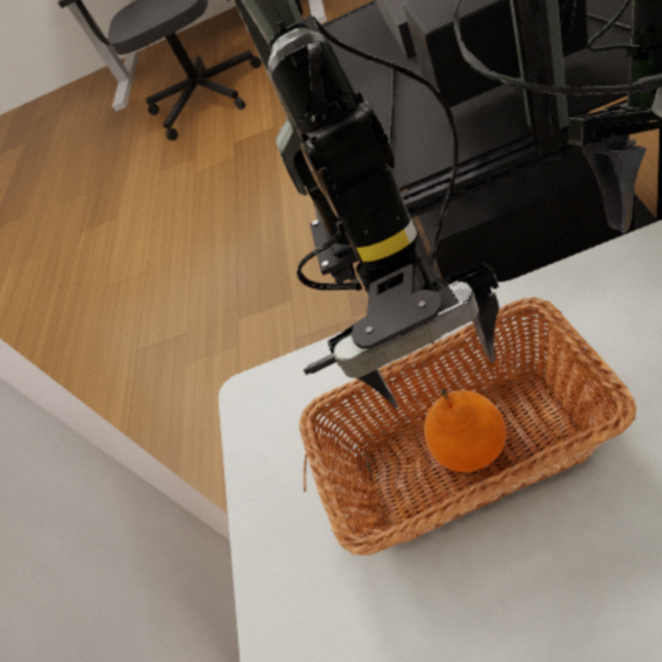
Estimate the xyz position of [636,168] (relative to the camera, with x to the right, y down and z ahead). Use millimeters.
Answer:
(234, -124, 475)

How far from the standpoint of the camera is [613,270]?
759 millimetres

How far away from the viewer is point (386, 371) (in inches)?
26.61

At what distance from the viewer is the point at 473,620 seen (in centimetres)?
57.7

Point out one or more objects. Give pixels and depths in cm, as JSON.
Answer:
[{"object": "orange produce", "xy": [469, 423], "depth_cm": 61.1}, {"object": "brown wicker basket", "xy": [565, 453], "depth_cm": 54.2}]

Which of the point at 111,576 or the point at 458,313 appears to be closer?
the point at 458,313

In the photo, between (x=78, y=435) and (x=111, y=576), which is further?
(x=78, y=435)

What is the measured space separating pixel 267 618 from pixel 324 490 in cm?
16.0

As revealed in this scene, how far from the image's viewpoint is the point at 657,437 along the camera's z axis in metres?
0.619

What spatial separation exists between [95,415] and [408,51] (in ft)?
2.871

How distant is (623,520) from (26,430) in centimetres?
70.0

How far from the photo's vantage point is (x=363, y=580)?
2.089 ft

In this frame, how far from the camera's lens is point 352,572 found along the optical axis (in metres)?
0.646

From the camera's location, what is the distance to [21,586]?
579mm

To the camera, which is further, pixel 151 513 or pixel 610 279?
pixel 151 513

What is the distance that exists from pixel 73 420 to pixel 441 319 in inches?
27.42

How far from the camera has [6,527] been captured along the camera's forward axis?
0.618 metres

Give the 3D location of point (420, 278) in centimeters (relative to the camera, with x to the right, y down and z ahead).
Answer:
(7.7, -4.5, 53.2)
